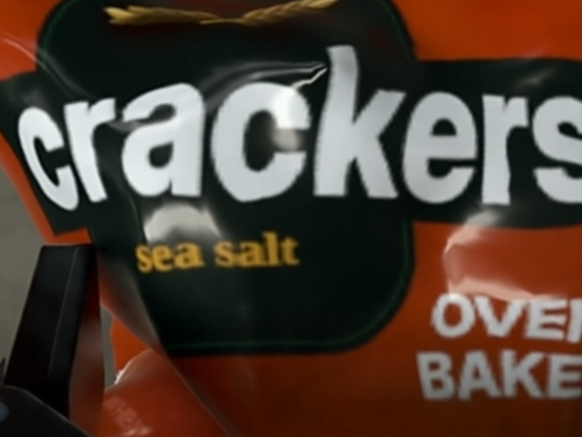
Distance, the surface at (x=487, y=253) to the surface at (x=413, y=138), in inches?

0.7 inches.

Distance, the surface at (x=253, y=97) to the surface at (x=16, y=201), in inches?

3.9 inches.

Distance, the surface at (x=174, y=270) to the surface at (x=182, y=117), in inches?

0.7 inches.

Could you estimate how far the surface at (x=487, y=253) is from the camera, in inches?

6.0 inches.

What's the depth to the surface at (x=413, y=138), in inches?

5.9 inches.

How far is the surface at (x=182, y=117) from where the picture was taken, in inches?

5.8 inches.

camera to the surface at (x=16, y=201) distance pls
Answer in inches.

9.2 inches.

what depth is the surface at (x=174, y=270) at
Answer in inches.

5.7 inches.

